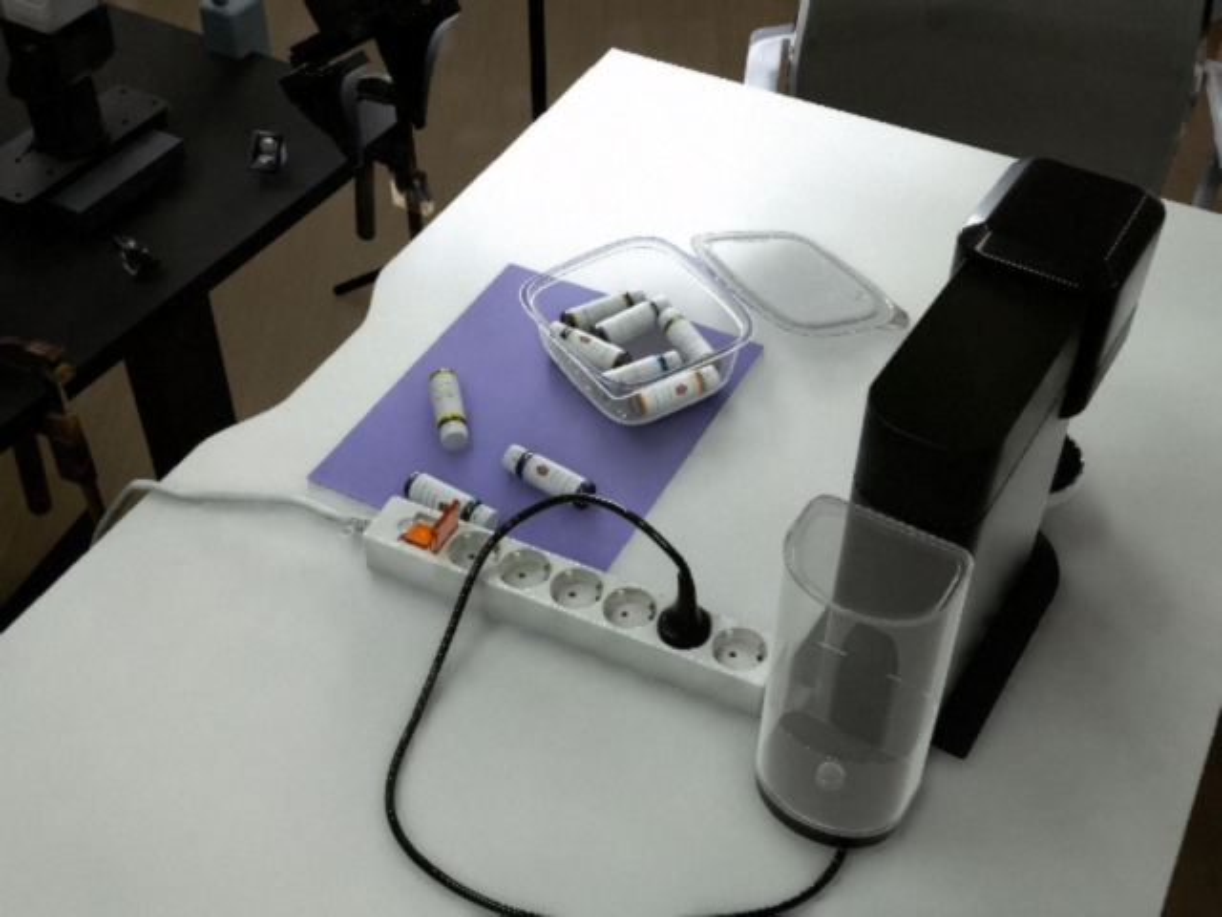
Question: Of the water tank lid located at x=844, y=537 and the white power strip located at x=726, y=673, which sits deeper in the scene?
Answer: the white power strip

Question: Give your best guess for how wide the water tank lid located at x=844, y=537 is. Measure in centimeters. Round it.
Answer: 10cm

Question: What distance separates the black power cable located at x=390, y=795 from the camera (centimeters)? Round it.
Answer: 101cm

